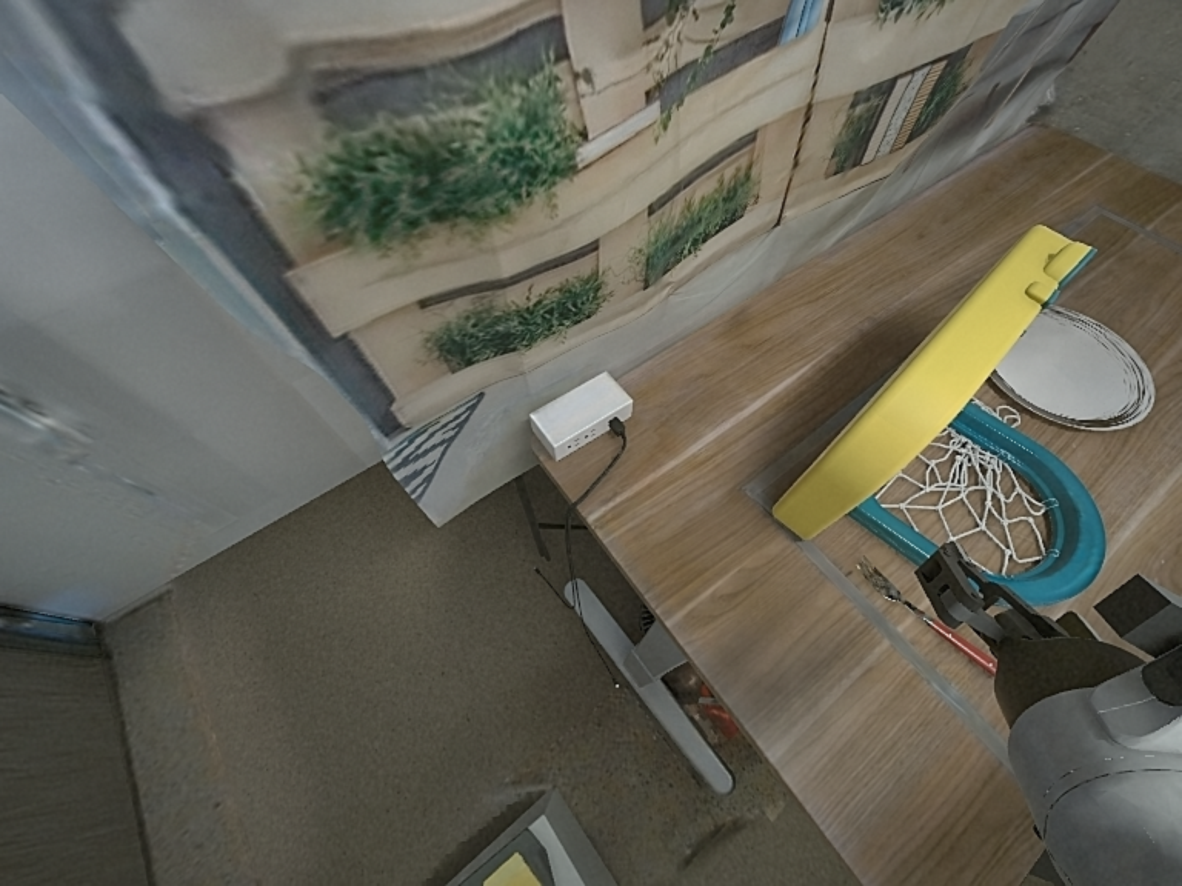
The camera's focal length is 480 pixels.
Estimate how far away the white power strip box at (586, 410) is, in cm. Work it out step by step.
Real size ≈ 14.5 cm
Opposite edges: (540, 439), (623, 389)
Size in the image = √((623 - 540)² + (439 - 389)²) = 97 px
Distance = focal length × real size / size in the image = 480 × 14.5 / 97 = 71.8 cm
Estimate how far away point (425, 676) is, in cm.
135.8
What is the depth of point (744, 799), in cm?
121.6
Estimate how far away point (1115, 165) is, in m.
1.064
